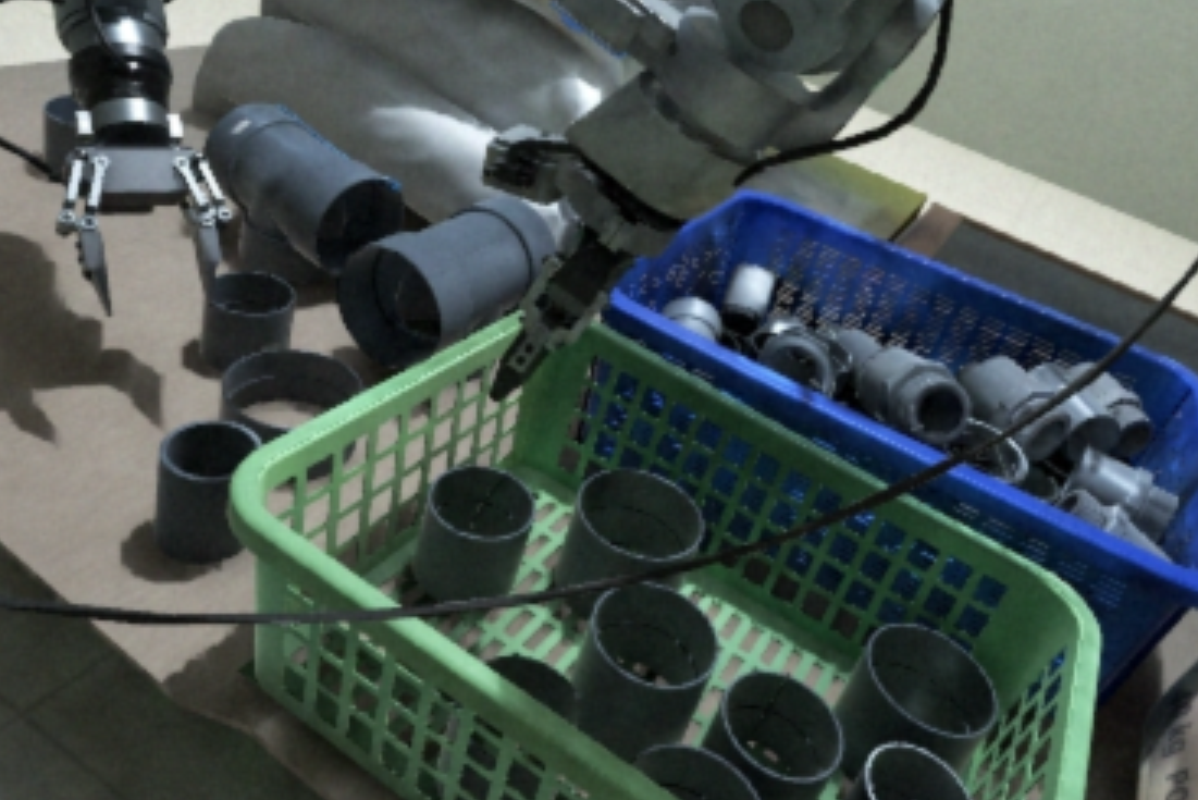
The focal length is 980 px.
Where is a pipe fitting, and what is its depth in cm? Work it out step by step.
Location: (905, 390)
Endpoints: (858, 374), (969, 417)
Apparent size = √((969 - 858)² + (417 - 374)²) = 119 px
Physical size ≈ 10.1 cm
Distance from the camera = focal length × physical size / apparent size = 980 × 10.1 / 119 = 83.2 cm
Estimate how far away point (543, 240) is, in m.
0.922
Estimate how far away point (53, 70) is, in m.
1.210
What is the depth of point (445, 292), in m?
0.794
